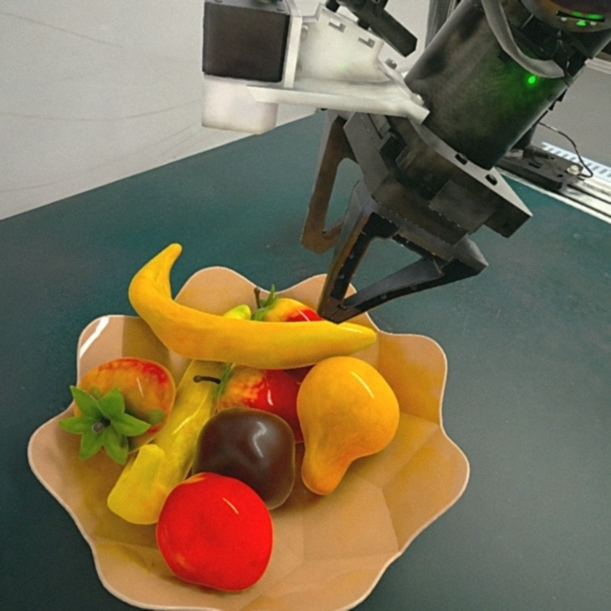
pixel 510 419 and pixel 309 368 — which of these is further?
pixel 510 419

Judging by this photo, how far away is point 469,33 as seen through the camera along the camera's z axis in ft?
0.688

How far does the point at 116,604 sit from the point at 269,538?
0.104 meters

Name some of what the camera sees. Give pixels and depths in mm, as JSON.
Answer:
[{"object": "yellow fruit", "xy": [340, 387], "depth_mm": 314}, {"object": "large yellow banana", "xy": [261, 344], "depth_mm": 338}, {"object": "red strawberry", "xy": [126, 407], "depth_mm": 295}]

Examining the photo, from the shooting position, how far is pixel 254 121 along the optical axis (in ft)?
0.712

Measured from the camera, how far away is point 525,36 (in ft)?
0.656

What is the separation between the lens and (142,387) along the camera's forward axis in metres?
0.300

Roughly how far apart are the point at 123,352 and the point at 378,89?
24.5cm

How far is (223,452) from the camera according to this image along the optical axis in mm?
299

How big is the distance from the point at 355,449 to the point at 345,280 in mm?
115

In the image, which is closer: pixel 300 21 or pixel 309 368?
pixel 300 21

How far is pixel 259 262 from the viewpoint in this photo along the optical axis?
53.6 cm

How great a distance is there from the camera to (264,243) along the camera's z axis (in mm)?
559

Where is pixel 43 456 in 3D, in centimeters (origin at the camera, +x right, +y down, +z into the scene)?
(-14.0, 8.1, 28.9)

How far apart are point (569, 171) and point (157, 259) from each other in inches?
21.30

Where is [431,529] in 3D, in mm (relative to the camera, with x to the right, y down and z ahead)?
(80, 141, 342)

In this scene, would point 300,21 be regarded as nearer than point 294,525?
Yes

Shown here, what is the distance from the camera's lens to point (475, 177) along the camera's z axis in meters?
0.208
